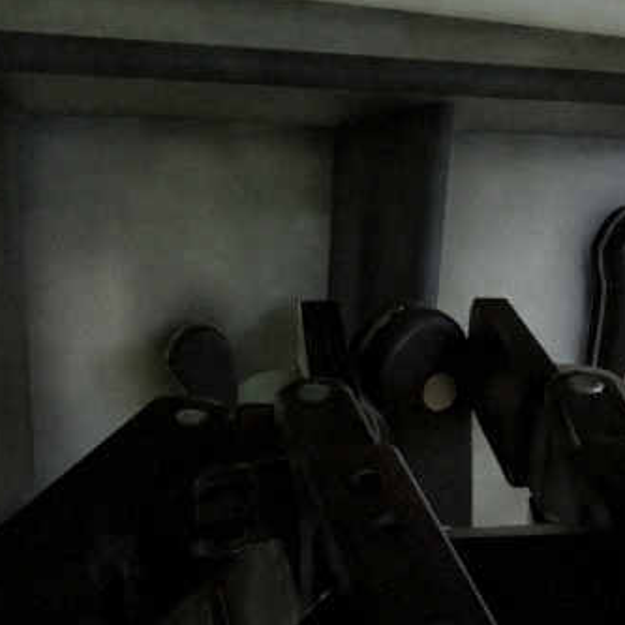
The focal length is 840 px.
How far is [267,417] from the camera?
0.128m

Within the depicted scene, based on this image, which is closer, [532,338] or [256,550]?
[532,338]

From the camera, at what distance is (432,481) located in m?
0.169

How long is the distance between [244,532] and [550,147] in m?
0.163

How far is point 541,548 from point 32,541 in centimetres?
5.8

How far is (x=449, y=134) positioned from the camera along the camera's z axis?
197mm

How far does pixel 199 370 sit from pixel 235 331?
0.018 m

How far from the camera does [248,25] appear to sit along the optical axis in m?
0.219

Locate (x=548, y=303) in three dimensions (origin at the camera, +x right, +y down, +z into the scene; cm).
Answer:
(7.1, -0.3, 25.2)

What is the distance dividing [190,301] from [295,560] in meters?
0.113

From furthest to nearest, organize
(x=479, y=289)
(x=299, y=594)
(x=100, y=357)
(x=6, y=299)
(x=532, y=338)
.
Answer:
1. (x=479, y=289)
2. (x=100, y=357)
3. (x=6, y=299)
4. (x=532, y=338)
5. (x=299, y=594)

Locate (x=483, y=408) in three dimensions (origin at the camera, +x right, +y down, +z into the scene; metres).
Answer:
(0.033, 0.018, 0.160)

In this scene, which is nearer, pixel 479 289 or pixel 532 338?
pixel 532 338

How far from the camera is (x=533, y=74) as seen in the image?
188mm

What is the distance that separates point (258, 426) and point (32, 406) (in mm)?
113

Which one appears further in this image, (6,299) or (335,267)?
(335,267)

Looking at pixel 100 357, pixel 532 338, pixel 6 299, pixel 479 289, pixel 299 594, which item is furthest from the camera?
pixel 479 289

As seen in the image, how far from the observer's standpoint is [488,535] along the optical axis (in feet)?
0.327

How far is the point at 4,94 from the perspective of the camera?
0.182m

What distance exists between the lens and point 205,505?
4.59 inches

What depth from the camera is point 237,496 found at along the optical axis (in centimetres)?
11.8

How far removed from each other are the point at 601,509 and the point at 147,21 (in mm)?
168

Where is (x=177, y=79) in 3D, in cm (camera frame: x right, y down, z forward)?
(-2.7, -4.6, 17.0)
